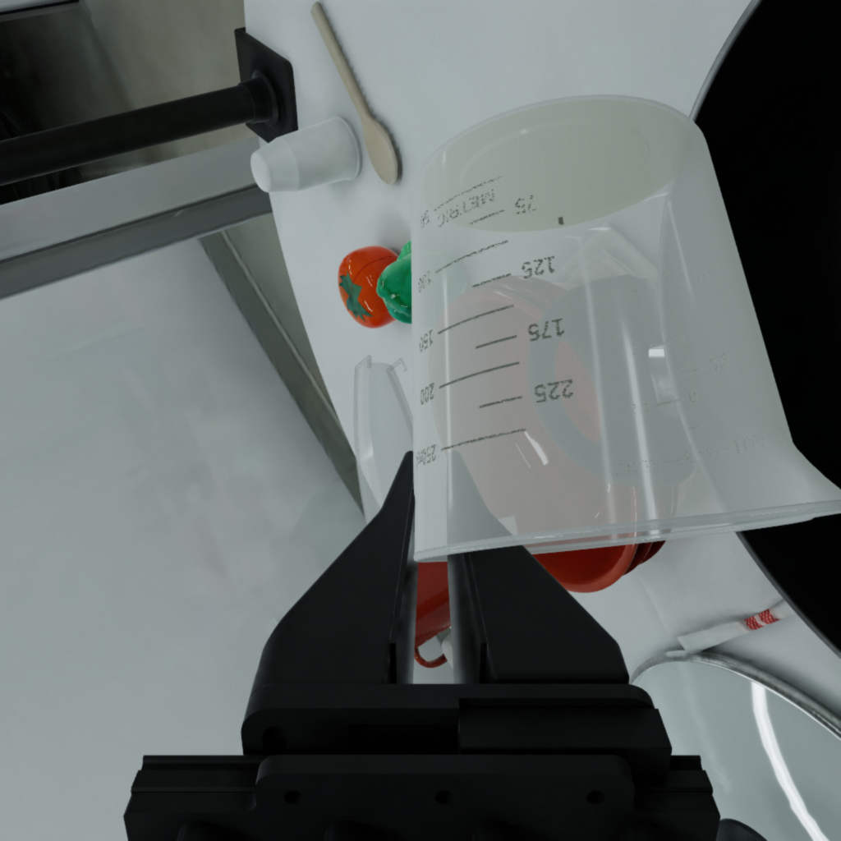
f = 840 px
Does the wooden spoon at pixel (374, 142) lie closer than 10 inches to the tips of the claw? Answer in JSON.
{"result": false}
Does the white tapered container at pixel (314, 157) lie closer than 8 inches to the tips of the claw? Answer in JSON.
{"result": false}
